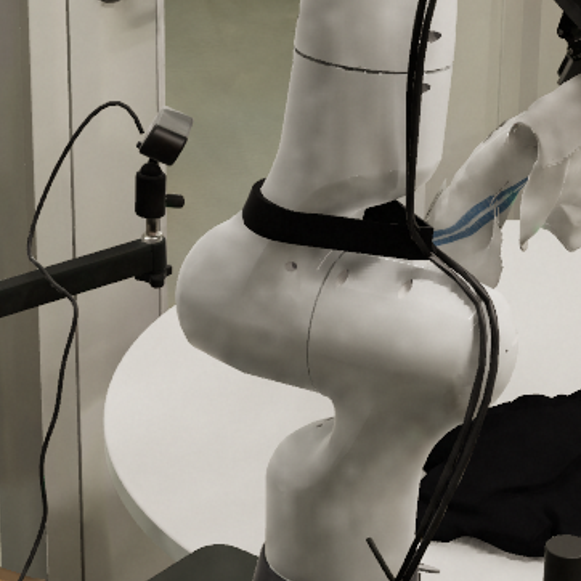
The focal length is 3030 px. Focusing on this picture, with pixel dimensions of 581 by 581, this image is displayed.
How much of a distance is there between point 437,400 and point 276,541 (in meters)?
0.194

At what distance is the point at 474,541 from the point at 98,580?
1.002m

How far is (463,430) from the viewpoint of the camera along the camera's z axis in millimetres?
2049

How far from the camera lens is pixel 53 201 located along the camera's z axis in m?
3.435

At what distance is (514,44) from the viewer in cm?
419.6

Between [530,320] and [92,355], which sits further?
[92,355]

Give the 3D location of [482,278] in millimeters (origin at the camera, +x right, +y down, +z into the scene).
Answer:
(179, -11, 2831)

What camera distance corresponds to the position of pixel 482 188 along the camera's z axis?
2.757m

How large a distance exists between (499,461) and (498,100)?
1448mm

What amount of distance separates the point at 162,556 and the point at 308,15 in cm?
184.6

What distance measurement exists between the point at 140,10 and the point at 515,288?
1.831 ft

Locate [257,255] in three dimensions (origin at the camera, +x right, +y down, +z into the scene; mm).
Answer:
(-23, -24, 2109)

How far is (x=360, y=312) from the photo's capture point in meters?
2.087

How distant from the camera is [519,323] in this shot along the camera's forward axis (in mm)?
3206

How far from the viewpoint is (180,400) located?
3046mm

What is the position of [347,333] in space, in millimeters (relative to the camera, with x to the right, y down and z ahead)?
(39, 29, 2089)

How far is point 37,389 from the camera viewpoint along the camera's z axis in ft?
11.538

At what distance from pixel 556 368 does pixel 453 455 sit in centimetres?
107.9

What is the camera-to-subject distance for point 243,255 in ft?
6.954
